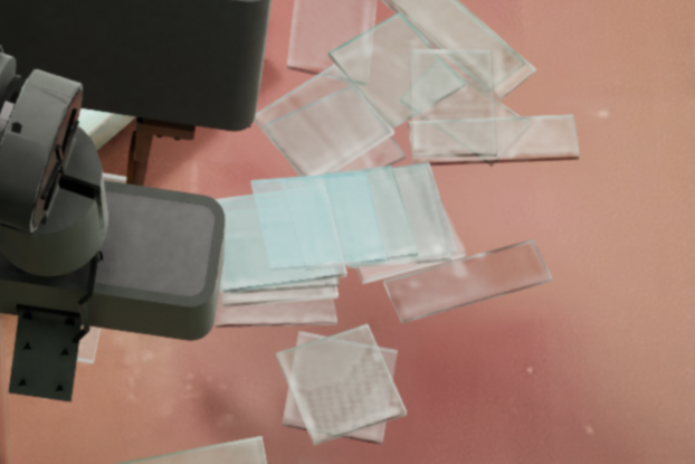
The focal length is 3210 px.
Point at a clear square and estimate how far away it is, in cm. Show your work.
Location: (325, 376)
Opposite edges: (325, 337), (357, 431)
Span in pixels = √((357 - 325)² + (431 - 337)²) = 99 px
Actual span ≈ 5.1 cm
Distance = focal length · actual span / span in pixels = 3210 · 5.1 / 99 = 165.4 cm
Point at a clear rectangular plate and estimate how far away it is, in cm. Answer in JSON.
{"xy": [296, 313], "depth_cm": 157.0}
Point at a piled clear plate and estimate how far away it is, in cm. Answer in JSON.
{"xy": [373, 67], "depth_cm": 162.9}
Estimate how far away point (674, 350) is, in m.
1.59
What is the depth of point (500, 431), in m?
1.56
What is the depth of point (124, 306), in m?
1.32
